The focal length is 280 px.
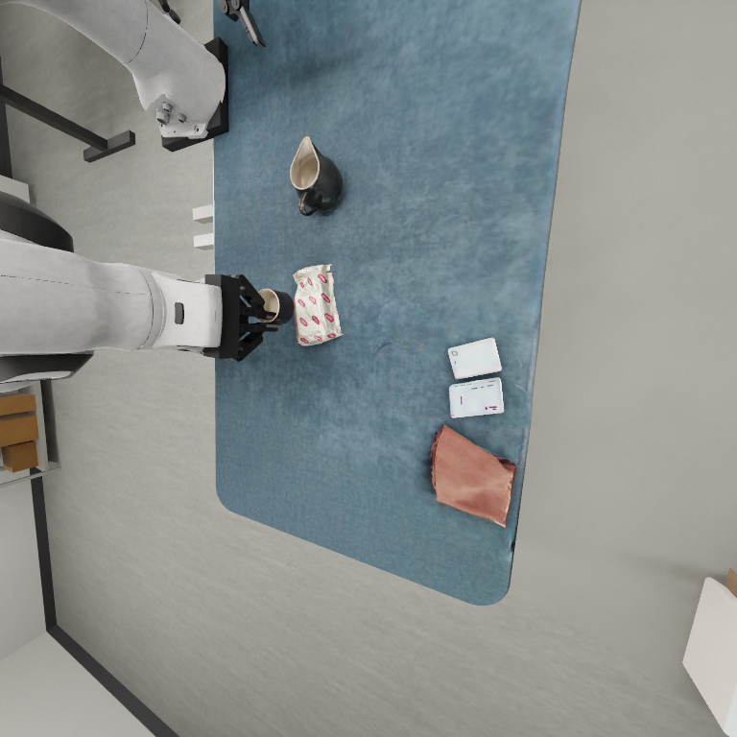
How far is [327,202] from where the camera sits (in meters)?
0.507

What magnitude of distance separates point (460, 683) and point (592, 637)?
0.663 m

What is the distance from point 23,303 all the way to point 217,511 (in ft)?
6.989

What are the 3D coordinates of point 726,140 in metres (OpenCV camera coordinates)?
(1.064, -0.677, 0.822)

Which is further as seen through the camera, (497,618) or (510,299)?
(497,618)

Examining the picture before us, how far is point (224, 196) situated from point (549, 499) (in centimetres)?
146.1

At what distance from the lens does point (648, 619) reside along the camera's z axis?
0.998m

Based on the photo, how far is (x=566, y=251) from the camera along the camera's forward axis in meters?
0.999

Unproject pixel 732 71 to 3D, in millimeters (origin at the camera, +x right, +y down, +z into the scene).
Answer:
(1060, -865, 806)

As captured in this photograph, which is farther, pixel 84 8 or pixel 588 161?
pixel 588 161

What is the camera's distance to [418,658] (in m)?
1.378

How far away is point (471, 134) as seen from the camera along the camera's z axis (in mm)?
432

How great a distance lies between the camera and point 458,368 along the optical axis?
1.465 feet

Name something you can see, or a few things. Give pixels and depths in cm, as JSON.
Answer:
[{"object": "rust orange cloth", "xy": [461, 480], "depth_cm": 46.3}, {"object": "black pitcher", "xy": [323, 179], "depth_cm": 47.6}, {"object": "small white box", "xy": [487, 348], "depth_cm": 42.7}]

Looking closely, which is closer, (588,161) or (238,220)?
(238,220)

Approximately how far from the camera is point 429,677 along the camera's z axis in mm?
1365

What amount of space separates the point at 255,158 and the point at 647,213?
1.196 m

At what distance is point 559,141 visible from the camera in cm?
39.2
